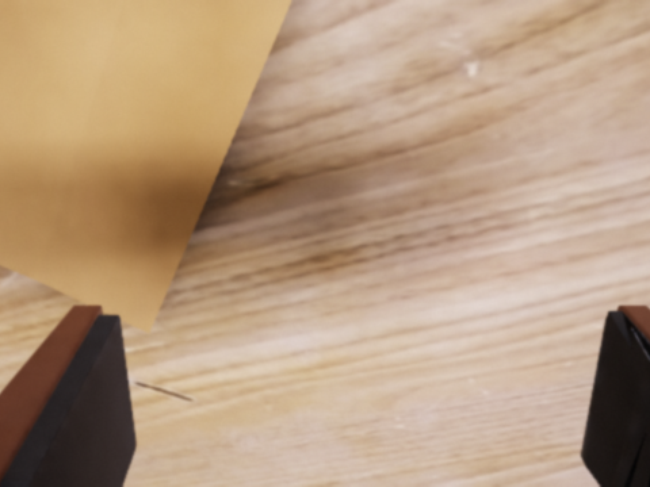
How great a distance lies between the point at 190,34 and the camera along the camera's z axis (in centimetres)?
14.6

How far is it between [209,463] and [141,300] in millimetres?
102

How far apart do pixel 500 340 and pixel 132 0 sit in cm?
15.1

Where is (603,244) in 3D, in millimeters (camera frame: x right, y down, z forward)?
(81, 0, 192)

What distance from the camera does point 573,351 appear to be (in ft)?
0.719

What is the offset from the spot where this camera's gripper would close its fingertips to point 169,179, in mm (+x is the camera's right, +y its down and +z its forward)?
(-45, -39, 66)

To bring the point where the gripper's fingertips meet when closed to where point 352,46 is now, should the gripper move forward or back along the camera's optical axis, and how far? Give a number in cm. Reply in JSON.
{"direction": "forward", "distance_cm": 5.5}

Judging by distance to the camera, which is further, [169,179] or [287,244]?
[287,244]

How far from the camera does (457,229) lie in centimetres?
19.0

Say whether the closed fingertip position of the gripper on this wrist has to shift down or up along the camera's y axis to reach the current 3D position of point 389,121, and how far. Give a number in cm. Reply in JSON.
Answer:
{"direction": "up", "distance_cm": 5.4}

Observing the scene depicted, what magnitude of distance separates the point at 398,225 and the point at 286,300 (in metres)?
0.046

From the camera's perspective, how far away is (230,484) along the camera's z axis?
27.4 centimetres

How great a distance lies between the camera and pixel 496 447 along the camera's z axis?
0.827ft

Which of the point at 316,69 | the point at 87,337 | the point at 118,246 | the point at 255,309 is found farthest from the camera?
the point at 255,309

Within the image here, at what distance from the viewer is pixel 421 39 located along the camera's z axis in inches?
6.18

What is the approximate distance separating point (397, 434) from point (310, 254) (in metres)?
0.092

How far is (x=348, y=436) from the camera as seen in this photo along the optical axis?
251 mm

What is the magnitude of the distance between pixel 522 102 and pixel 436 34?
2.9cm

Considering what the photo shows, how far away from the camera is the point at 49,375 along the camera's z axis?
0.080m

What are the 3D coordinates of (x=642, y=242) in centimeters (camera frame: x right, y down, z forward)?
(9.2, 0.0, 19.1)

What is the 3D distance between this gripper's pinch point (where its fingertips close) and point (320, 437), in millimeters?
159

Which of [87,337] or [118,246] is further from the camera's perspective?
[118,246]

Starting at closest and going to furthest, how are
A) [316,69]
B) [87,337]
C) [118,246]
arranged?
[87,337] < [316,69] < [118,246]

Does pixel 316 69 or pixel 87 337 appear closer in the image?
pixel 87 337

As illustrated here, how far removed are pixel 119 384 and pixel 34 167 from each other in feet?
0.325

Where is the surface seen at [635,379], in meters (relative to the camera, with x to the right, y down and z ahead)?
(0.042, 0.019, 0.090)

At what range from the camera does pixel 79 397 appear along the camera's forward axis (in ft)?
0.260
